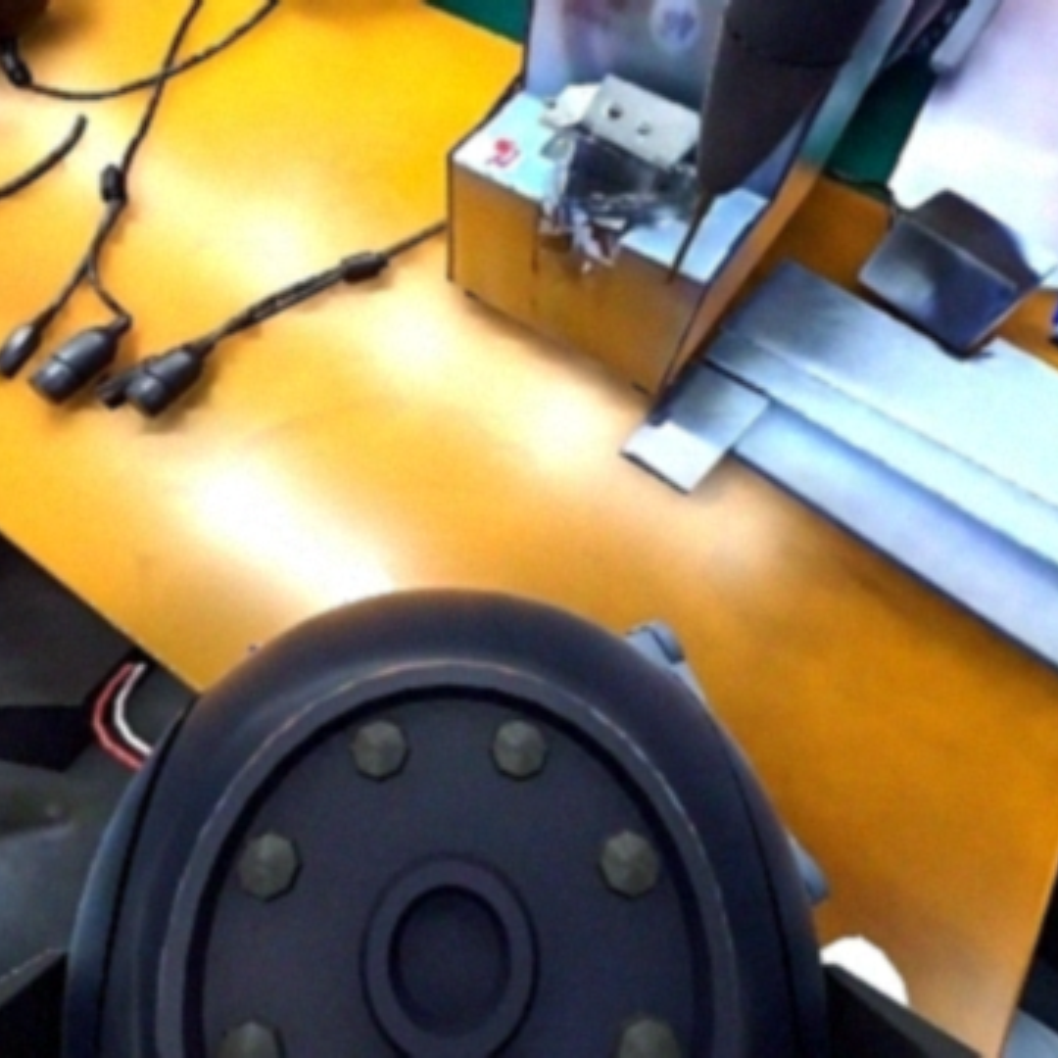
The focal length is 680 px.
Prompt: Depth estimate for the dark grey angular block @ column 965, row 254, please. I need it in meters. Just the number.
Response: 0.316

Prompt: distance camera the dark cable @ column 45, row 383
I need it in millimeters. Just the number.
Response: 310

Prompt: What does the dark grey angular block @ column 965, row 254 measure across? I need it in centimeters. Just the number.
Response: 6.6

